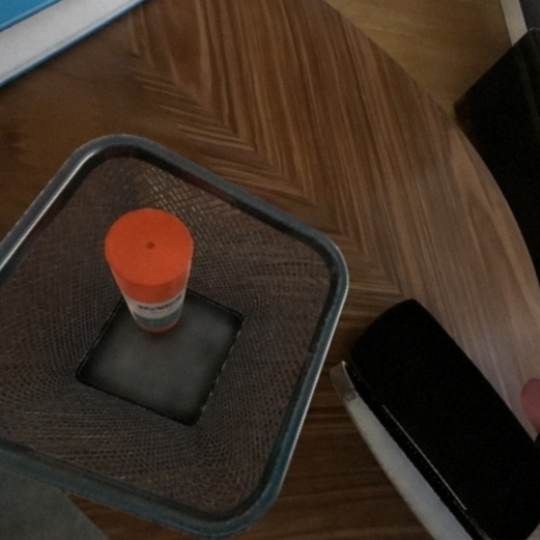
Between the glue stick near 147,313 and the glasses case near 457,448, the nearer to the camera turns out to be the glue stick.
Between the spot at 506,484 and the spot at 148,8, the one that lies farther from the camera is the spot at 148,8.
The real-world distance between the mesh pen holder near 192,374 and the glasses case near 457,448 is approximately 17.7 cm.
